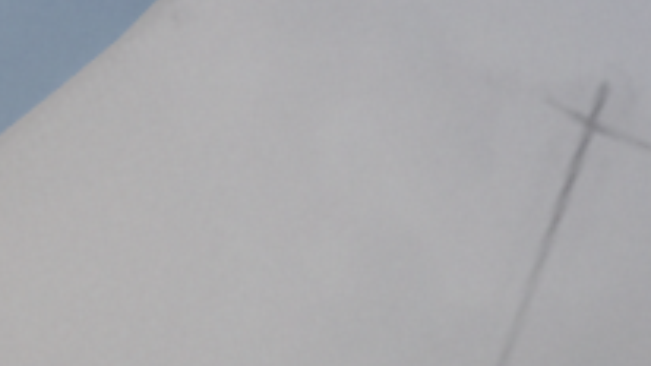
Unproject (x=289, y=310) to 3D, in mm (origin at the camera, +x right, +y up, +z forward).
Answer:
(-8, -28, 320)

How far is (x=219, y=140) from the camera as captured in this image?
0.341 m

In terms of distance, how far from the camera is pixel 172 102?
0.347 metres

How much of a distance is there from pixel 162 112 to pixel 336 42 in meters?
0.045

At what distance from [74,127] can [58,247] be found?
3.1cm

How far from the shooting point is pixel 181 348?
0.317 m

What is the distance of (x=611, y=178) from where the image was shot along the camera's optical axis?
1.089 feet

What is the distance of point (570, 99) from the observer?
342 millimetres

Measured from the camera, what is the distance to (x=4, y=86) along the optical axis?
0.353m

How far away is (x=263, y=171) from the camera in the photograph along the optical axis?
0.337m

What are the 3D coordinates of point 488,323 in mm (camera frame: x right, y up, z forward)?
(35, -30, 316)

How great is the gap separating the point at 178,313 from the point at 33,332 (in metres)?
0.032

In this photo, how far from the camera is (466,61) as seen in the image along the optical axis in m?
0.349

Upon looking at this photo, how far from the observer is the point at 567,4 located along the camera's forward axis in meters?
0.355

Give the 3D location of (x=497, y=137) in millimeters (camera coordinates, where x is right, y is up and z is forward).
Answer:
(40, 11, 338)
